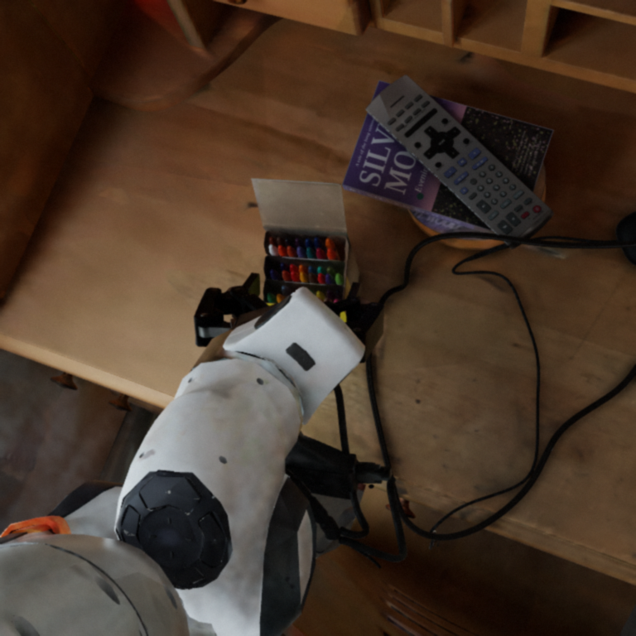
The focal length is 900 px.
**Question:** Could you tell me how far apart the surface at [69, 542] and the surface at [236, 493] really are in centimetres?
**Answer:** 14.5

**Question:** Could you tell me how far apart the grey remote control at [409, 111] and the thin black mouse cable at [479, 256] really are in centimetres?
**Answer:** 15.3

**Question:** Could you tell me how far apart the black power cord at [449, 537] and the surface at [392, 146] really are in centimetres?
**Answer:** 35.4

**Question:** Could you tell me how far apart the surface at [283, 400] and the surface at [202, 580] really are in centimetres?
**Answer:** 13.1

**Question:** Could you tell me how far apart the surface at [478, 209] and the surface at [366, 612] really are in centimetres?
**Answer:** 39.9

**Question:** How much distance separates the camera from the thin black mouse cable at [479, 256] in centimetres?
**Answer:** 85.9

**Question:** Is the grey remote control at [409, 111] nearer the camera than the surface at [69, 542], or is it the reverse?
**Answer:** surface at [69, 542]

